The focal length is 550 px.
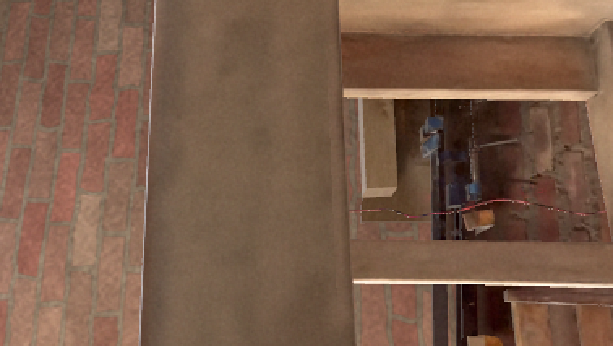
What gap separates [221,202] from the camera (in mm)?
66

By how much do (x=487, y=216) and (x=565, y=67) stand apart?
3.974ft

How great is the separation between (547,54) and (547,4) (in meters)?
0.043

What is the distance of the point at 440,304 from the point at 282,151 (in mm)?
1537

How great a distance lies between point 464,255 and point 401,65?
12.5 cm

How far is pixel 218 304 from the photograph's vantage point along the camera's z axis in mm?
63

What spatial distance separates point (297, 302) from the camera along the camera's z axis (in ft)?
0.207

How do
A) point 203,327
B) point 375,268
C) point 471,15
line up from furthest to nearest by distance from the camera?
point 471,15 → point 375,268 → point 203,327

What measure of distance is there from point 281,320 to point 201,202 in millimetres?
17

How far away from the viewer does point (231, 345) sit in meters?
0.061

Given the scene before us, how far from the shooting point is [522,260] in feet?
1.091

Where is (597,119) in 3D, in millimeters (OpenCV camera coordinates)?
(184, -34, 372)

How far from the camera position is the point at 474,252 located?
1.088 feet

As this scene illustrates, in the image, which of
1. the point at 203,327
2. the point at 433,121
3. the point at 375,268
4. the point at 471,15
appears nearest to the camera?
the point at 203,327

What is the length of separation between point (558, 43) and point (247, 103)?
1.186ft

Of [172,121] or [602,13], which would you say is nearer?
[172,121]

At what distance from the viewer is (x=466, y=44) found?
372 mm

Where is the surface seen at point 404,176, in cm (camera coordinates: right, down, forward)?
(29.6, 1.1, 173.2)

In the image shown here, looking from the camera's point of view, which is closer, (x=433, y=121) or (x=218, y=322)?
(x=218, y=322)

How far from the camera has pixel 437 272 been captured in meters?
0.327

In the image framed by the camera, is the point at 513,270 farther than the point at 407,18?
No

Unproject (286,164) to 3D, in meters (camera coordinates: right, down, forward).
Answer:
(-0.003, -0.001, 0.067)

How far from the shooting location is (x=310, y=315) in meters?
0.063
